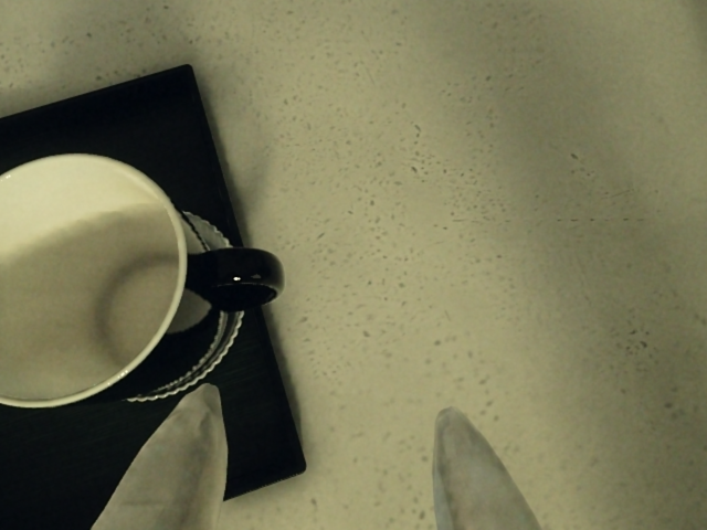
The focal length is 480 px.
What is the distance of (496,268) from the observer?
0.27 m

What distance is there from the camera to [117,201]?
212 millimetres

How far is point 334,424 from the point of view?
0.823 feet

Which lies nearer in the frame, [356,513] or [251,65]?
[356,513]

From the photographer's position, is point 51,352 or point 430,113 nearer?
point 51,352

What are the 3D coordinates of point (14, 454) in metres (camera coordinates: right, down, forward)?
(-0.173, 0.097, 0.245)

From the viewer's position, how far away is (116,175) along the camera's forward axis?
7.32 inches

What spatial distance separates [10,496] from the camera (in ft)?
0.79

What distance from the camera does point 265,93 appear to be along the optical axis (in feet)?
1.00

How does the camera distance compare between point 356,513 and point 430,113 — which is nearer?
point 356,513

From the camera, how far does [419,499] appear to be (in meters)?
0.24

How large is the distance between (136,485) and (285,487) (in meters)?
0.19

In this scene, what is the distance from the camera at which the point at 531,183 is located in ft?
0.93

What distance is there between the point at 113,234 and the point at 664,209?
30.3cm

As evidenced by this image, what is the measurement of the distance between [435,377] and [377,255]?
7.4 centimetres

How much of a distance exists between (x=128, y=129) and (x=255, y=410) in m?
0.19

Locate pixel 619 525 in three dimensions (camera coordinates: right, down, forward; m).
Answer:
(0.131, 0.128, 0.236)

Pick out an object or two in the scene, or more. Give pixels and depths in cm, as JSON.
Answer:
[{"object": "black cup", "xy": [119, 274], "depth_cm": 25.6}]
